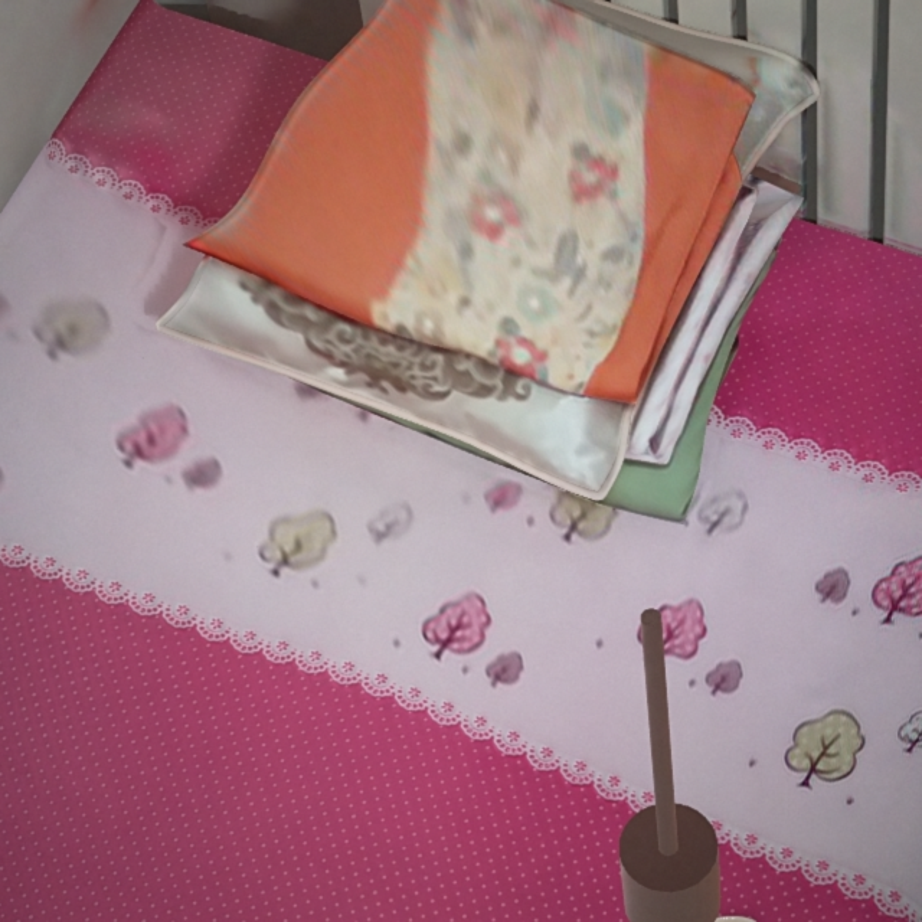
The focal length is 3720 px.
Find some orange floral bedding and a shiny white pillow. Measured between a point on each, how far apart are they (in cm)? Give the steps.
Orange floral bedding: at (499, 216), depth: about 386.3 cm
Shiny white pillow: at (272, 321), depth: about 394.2 cm
Offset in the image plane: about 26.2 cm
Depth offset = 394.2 - 386.3 = 7.9 cm
Total distance = sqrt(offset in the image plane^2 + depth offset^2) = sqrt(26.2^2 + 7.9^2) = 27.4 cm
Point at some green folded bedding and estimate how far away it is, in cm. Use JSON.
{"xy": [674, 497], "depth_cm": 397.4}
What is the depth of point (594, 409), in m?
3.853
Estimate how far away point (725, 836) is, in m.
3.783
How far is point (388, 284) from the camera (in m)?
3.867
